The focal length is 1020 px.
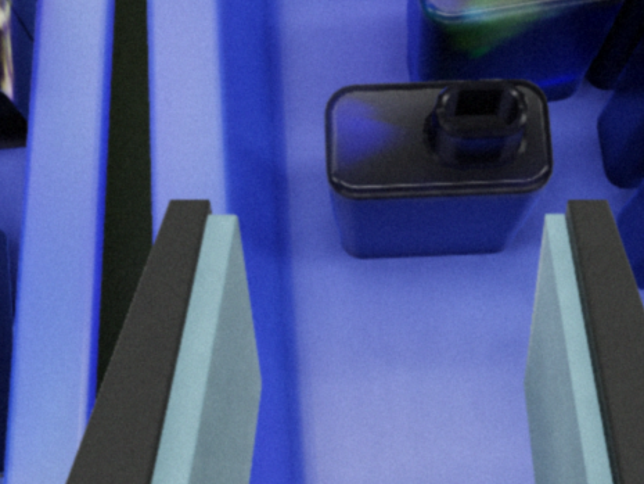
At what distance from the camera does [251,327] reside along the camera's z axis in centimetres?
11.8

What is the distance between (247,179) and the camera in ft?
0.747

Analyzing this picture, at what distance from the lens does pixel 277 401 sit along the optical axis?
22.8 centimetres

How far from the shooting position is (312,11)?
260 mm

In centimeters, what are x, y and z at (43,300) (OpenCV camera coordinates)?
(-5.6, 1.2, 21.2)

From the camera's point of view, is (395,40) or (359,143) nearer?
(359,143)

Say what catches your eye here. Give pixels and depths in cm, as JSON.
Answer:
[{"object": "black rectangular case", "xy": [448, 136], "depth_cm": 17.8}]

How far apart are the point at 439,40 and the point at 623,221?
67 mm

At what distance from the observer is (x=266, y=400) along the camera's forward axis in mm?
221

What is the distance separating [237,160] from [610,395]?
0.483 feet

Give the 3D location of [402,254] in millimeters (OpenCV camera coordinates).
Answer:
(19, 3, 240)

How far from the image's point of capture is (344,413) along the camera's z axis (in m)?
0.236

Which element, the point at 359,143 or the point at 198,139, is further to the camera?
the point at 198,139

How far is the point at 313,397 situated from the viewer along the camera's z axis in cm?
23.8

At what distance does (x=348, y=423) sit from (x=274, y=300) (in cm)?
3.3

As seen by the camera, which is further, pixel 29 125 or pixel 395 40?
pixel 395 40

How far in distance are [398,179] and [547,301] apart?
0.290 ft

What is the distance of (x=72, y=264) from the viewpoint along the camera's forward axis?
21.4 cm
